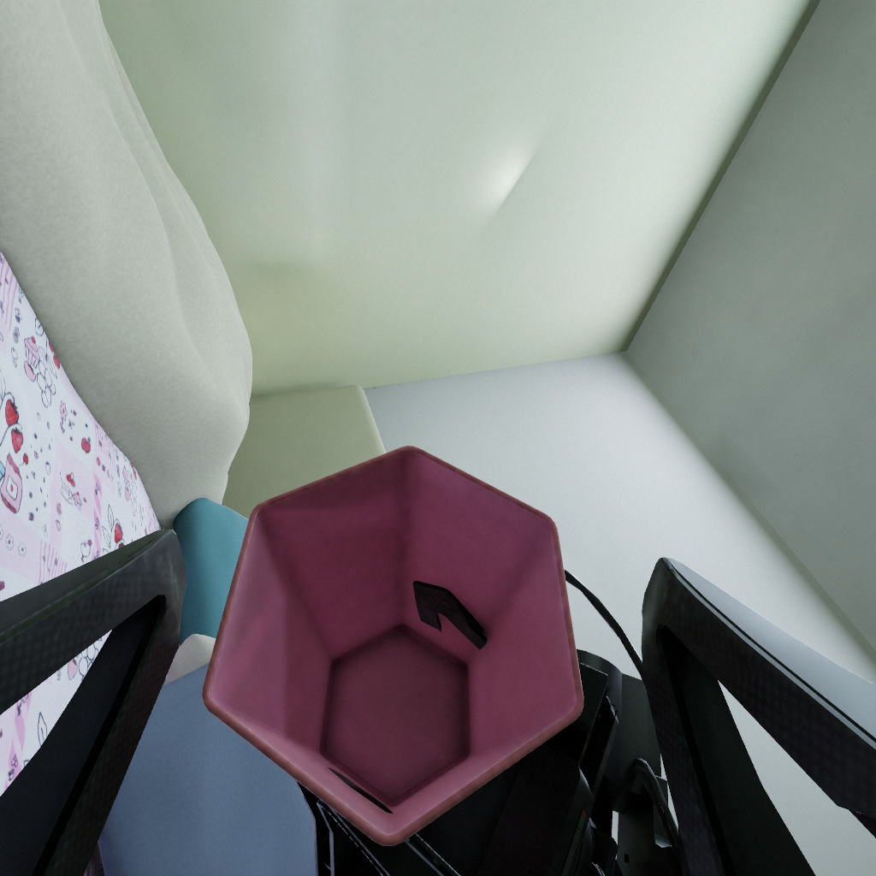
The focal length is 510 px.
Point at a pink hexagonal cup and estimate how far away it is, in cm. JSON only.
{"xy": [307, 581], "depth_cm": 13.4}
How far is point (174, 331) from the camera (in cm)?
90.0
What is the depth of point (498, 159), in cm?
167.7
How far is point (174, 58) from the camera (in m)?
1.211
